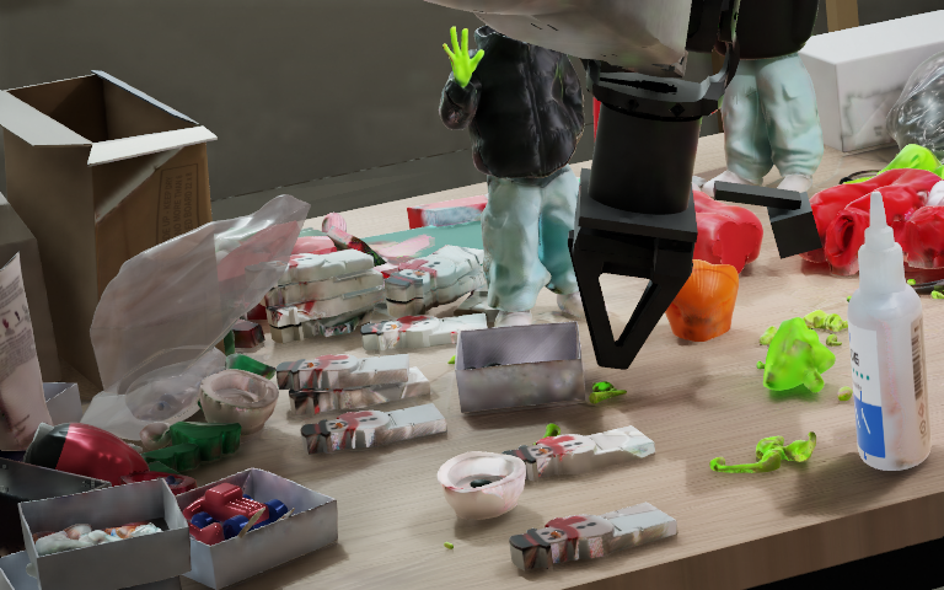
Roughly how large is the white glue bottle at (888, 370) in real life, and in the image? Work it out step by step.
Physical size: about 11.4 cm
Edges: (880, 248), (896, 470)
Size in pixels = sqrt((896 - 880)^2 + (470 - 248)^2) = 223 px
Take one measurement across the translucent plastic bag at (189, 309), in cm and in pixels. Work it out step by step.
Physical size: about 7.5 cm
Edges: (119, 269), (228, 332)
Size in pixels = sqrt((228 - 119)^2 + (332 - 269)^2) = 126 px
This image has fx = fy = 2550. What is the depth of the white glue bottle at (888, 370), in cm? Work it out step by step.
Distance from the camera = focal length * physical size / size in pixels = 2550 * 11.4 / 223 = 130.4 cm
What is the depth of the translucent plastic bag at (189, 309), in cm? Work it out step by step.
Distance from the camera = focal length * physical size / size in pixels = 2550 * 7.5 / 126 = 151.8 cm
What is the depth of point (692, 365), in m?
1.495
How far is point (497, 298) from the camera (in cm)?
159.0
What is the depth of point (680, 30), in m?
1.326
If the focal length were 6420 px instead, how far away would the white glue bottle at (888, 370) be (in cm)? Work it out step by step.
Distance from the camera = focal length * physical size / size in pixels = 6420 * 11.4 / 223 = 328.2 cm
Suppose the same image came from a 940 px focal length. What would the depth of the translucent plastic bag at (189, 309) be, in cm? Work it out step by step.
Distance from the camera = focal length * physical size / size in pixels = 940 * 7.5 / 126 = 56.0 cm
